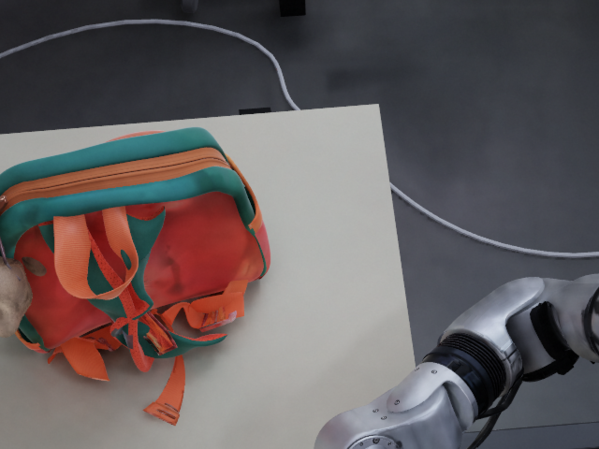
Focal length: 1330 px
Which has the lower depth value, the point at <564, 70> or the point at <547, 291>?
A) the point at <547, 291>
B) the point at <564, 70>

A

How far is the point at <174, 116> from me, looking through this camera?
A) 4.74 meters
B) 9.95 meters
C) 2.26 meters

C

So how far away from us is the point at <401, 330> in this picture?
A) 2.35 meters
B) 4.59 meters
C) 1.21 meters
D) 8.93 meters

C

